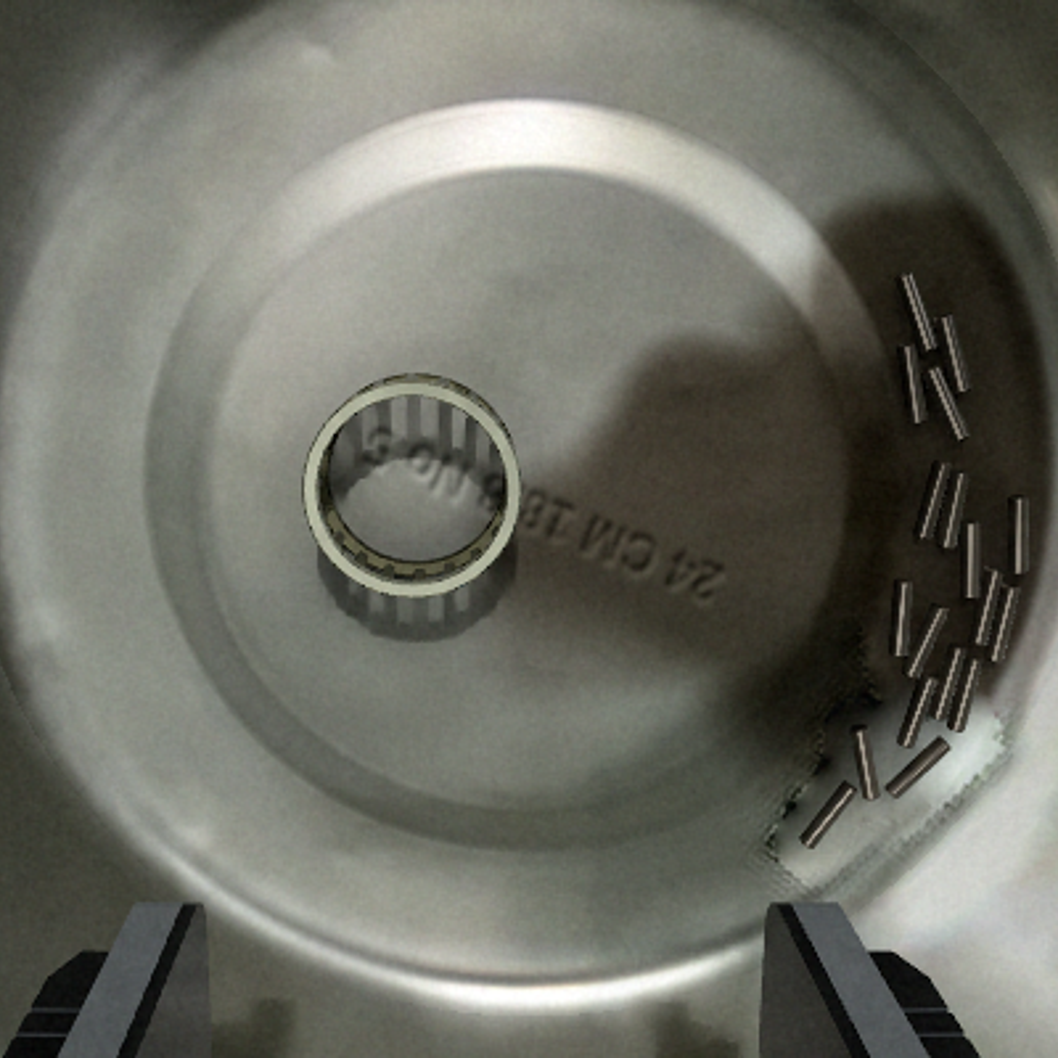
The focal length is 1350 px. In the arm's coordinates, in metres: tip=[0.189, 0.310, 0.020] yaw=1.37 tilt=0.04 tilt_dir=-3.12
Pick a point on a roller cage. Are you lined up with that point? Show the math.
Roller cage: at (408, 382)
Spot straight below the gripper: (480, 728)
Offset right in the picture ≈ -0.011 m
Offset up in the picture ≈ 0.060 m
Picture right, in the arm's axes = (cos(yaw), sin(yaw)) = (cos(1.37), sin(1.37)) = (0.199, 0.980)
Picture up, in the arm's axes = (-sin(yaw), cos(yaw)) = (-0.980, 0.199)
Move = offset right × picture right + offset up × picture up = -0.011 × (0.199, 0.980) + 0.060 × (-0.980, 0.199) = (-0.061, 0.001) m
Target = tip + move = (0.189, 0.310) + (-0.061, 0.001) = (0.128, 0.311) m
Distance to move = √((-0.061)² + 0.001²) = 0.061 m
Lined up (within 0.02 m)? 0.061 ≥ 0.02, so no
